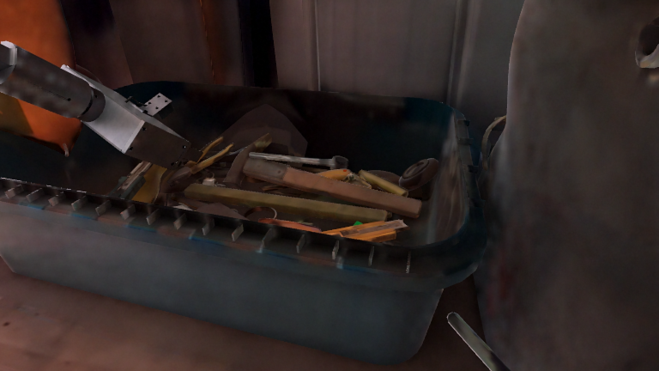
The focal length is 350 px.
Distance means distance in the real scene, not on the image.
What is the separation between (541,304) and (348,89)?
46.6 centimetres

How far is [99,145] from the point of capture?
579 millimetres

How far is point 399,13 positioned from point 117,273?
514mm

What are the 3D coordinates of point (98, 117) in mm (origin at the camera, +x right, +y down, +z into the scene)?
(-271, -80, 407)

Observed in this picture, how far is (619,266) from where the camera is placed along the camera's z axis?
180 mm

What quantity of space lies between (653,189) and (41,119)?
61.6cm

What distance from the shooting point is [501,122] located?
478 millimetres

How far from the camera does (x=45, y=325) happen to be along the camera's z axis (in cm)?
36.9

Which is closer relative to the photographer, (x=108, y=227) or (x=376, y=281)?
(x=376, y=281)

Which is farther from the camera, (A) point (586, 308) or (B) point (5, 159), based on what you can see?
(B) point (5, 159)

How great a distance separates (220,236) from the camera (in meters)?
0.270

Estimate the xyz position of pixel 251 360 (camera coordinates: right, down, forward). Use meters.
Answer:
(-0.074, 0.167, 0.333)

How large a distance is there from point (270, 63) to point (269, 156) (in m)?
0.234

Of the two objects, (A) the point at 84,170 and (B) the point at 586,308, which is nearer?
(B) the point at 586,308

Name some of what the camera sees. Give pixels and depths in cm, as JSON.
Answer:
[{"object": "long yellow strip", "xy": [259, 199], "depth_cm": 51.9}, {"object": "yellow handled pliers", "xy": [184, 173], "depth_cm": 58.6}, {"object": "silver ring wrench", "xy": [338, 160], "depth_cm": 62.6}]

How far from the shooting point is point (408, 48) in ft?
1.822

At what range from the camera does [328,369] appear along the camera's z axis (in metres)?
0.324

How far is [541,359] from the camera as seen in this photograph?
0.745 feet
